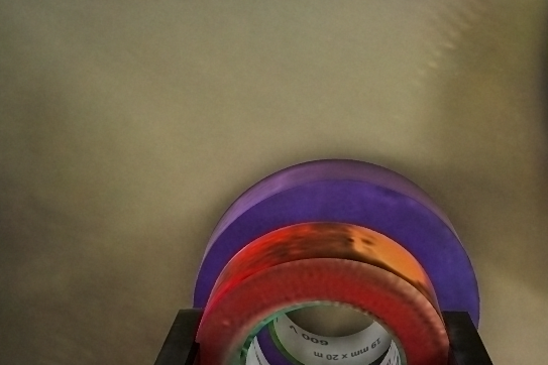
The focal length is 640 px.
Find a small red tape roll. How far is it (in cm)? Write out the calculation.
Pixel: (372, 287)
Edges: (205, 310), (439, 310)
Size in the image = 439 − 205 = 234 px
True size ≈ 4.3 cm
Distance from the camera = focal length × true size ÷ size in the image = 640 × 4.3 ÷ 234 = 11.8 cm
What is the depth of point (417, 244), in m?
0.155
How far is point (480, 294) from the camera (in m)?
0.180
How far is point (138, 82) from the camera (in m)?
0.162
